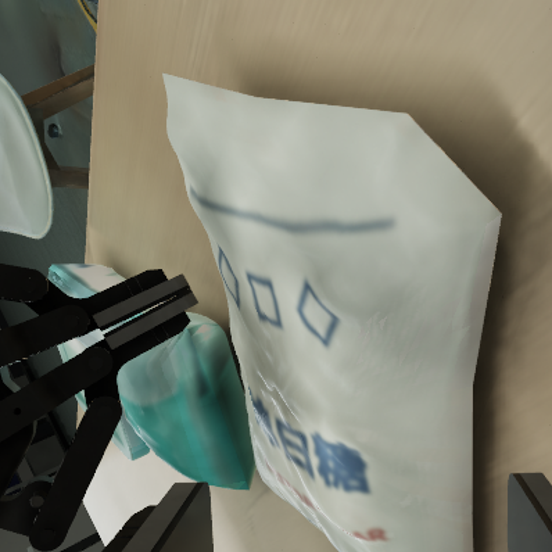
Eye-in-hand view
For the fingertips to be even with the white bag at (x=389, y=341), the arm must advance 3 centimetres.
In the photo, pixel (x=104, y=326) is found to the left of the gripper.
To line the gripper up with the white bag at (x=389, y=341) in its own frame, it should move 1 centimetre to the right and 4 centimetres up.
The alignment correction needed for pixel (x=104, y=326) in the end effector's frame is 10 centimetres left and 3 centimetres up.
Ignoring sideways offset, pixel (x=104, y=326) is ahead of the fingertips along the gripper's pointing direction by 10 centimetres.
